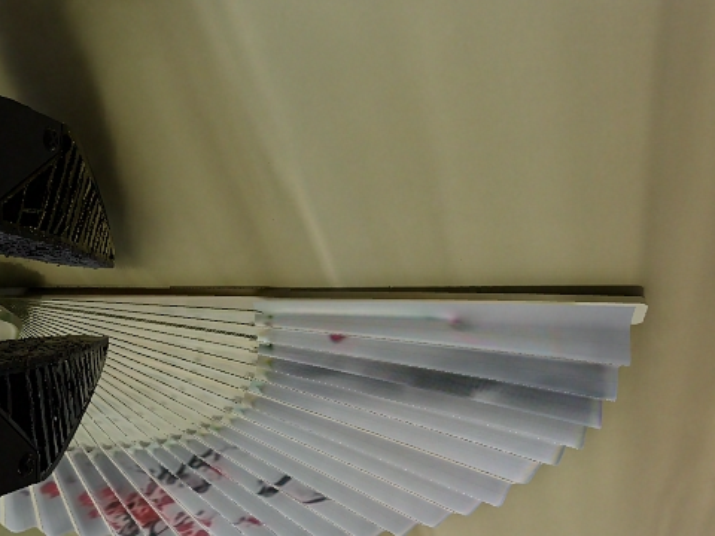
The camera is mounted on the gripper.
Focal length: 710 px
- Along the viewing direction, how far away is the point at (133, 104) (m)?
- 0.171 m
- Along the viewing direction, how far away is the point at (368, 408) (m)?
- 0.241 m
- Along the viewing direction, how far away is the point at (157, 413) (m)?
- 0.262 m
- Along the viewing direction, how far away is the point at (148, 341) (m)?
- 0.231 m
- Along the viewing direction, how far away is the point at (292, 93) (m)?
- 0.164 m
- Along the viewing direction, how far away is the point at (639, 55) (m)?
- 0.149 m
